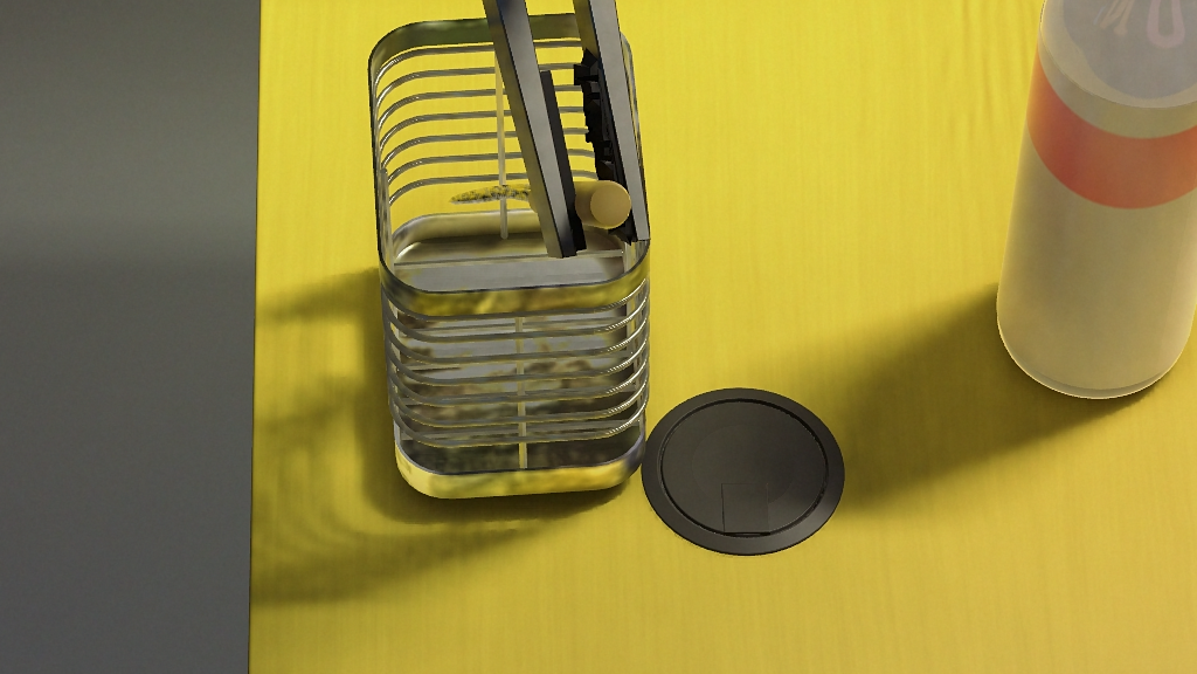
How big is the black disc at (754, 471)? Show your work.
Real span ≈ 6.1 cm
Endpoints: (640, 471), (845, 471)
Span in the image = 845 − 640 = 205 px
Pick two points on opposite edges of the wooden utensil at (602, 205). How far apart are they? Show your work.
Real span ≈ 1.2 cm
Endpoints: (601, 180), (604, 228)
Span in the image = √((604 − 601)² + (228 − 180)²) = 48 px
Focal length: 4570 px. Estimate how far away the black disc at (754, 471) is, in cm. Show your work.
Depth = focal length × real span ÷ span in the image = 4570 × 6.1 ÷ 205 = 136.0 cm
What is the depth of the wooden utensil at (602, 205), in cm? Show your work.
Depth = focal length × real span ÷ span in the image = 4570 × 1.2 ÷ 48 = 114.2 cm
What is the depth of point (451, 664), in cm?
132.6
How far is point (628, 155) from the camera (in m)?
1.182
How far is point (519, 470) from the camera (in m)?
1.345
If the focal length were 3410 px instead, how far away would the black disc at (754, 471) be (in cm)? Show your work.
Depth = focal length × real span ÷ span in the image = 3410 × 6.1 ÷ 205 = 101.5 cm
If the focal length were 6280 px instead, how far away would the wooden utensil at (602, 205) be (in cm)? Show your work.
Depth = focal length × real span ÷ span in the image = 6280 × 1.2 ÷ 48 = 157.0 cm
